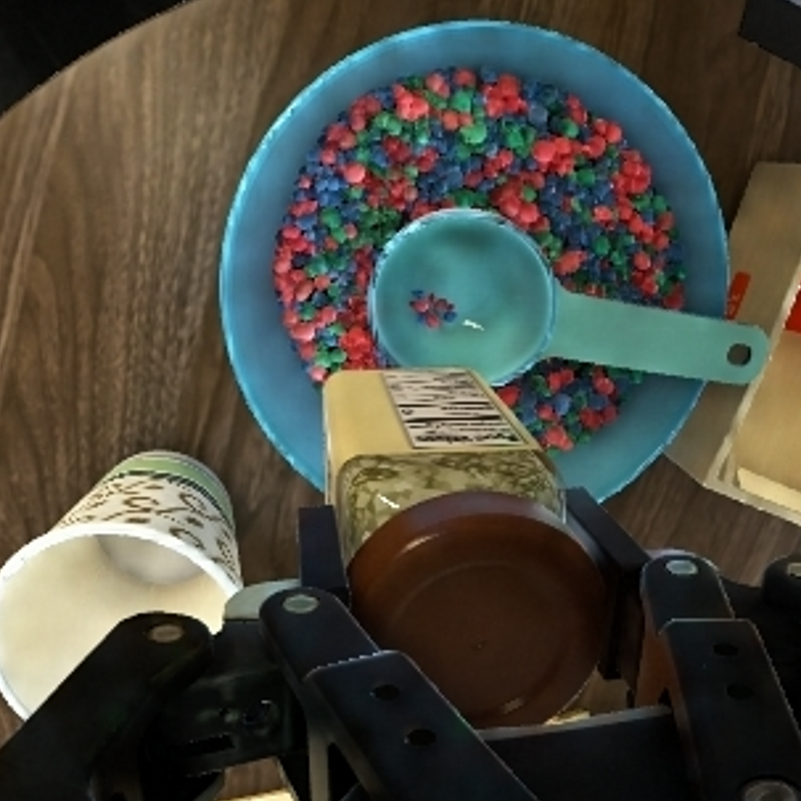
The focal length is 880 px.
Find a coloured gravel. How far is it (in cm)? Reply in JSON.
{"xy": [506, 186], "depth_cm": 29.3}
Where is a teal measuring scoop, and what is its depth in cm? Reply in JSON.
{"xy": [440, 307], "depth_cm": 30.7}
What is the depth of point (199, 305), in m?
0.347
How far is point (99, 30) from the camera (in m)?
1.297
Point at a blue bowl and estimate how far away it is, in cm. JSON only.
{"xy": [355, 75], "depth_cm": 26.9}
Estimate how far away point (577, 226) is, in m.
0.290
